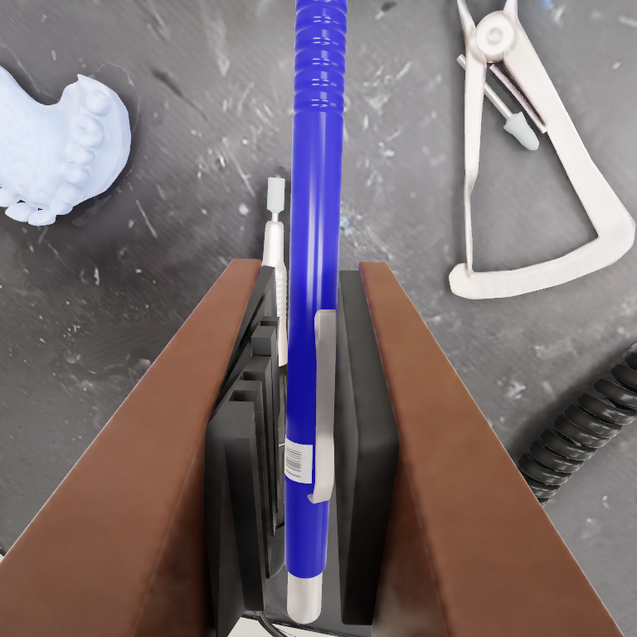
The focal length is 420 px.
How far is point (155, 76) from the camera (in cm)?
16.2
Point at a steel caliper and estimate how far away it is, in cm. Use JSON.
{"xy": [526, 65], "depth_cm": 13.5}
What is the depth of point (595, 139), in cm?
14.3
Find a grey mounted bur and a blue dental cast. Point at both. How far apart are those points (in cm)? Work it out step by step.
Grey mounted bur: pixel (274, 186), depth ≈ 15.4 cm
Blue dental cast: pixel (72, 143), depth ≈ 15.4 cm
Difference in the image plane ≈ 7.6 cm
Depth difference = 15.4 - 15.4 = 0.0 cm
Total distance = √(difference in the image plane² + depth difference²) = √(7.6² + 0.0²) = 7.6 cm
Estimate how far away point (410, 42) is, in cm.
14.3
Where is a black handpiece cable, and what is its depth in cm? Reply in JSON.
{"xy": [533, 471], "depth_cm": 17.0}
